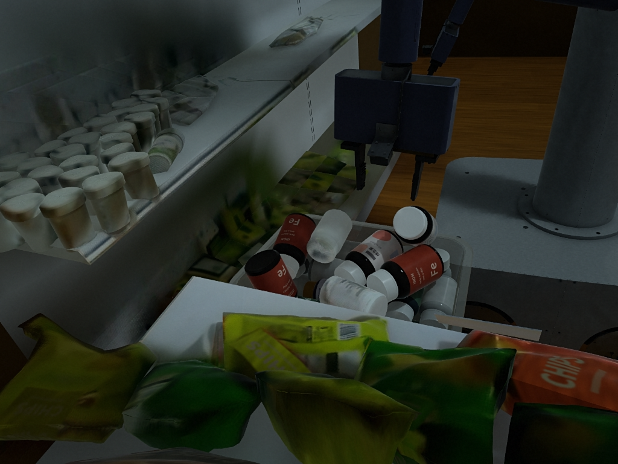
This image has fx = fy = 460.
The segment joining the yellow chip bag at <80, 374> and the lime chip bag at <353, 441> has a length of twenty-four centimetres.
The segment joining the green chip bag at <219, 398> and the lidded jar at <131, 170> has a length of forty-five centimetres.
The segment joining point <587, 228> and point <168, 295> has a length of one hundred six centimetres.
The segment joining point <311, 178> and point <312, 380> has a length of one hundred forty-six centimetres.
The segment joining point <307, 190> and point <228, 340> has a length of one hundred twenty-nine centimetres.
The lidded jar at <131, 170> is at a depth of sixty-eight centimetres.
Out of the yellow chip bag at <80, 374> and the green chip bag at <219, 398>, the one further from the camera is the yellow chip bag.
